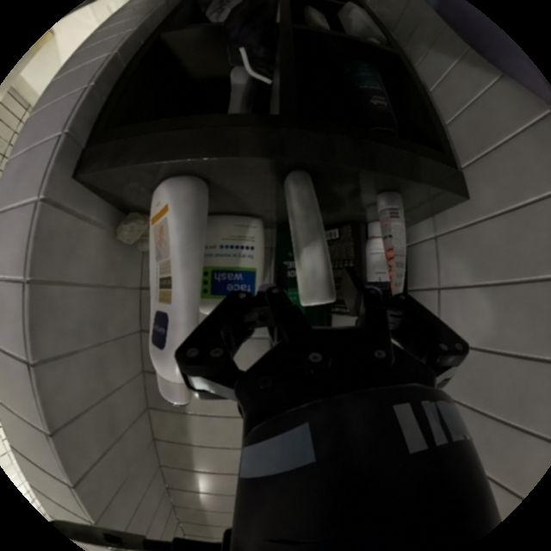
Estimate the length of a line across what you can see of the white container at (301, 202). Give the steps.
Real size ~ 2.8 cm
Edges: (292, 239), (325, 234)
Apparent size = sqrt((325 - 292)**2 + (239 - 234)**2) = 33 px
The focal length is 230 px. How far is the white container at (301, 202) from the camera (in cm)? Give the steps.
Distance from the camera = focal length * real size / apparent size = 230 * 2.8 / 33 = 19.5 cm
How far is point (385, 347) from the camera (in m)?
0.082
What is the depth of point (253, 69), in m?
0.287
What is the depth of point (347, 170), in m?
0.187
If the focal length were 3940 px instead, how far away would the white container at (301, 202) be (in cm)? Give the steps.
Distance from the camera = focal length * real size / apparent size = 3940 * 2.8 / 33 = 334.3 cm
